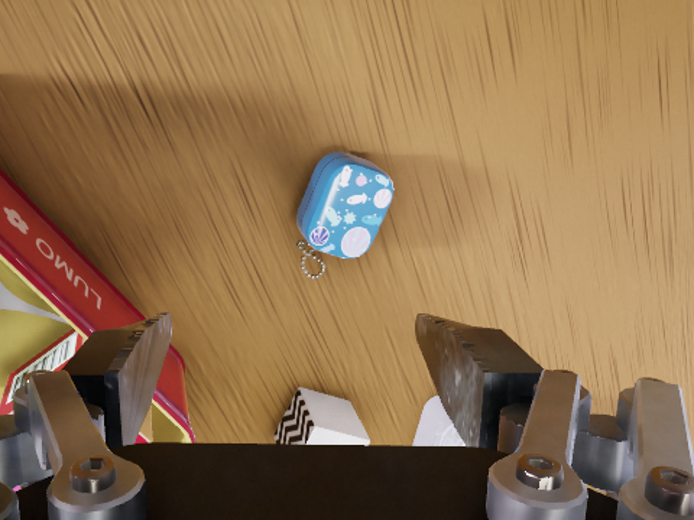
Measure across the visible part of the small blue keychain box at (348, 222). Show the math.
Real size ~ 3.4 cm
Opposite edges: (301, 202), (375, 235)
Size in the image = sqrt((375 - 301)**2 + (235 - 202)**2) = 81 px
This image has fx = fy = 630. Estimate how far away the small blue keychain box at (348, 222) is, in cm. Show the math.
Depth = focal length * real size / size in the image = 630 * 3.4 / 81 = 26.4 cm
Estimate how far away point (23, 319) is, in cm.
26.5
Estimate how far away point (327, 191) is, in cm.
24.9
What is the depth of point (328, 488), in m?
0.082
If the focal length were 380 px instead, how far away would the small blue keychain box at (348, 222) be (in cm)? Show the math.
Depth = focal length * real size / size in the image = 380 * 3.4 / 81 = 16.0 cm
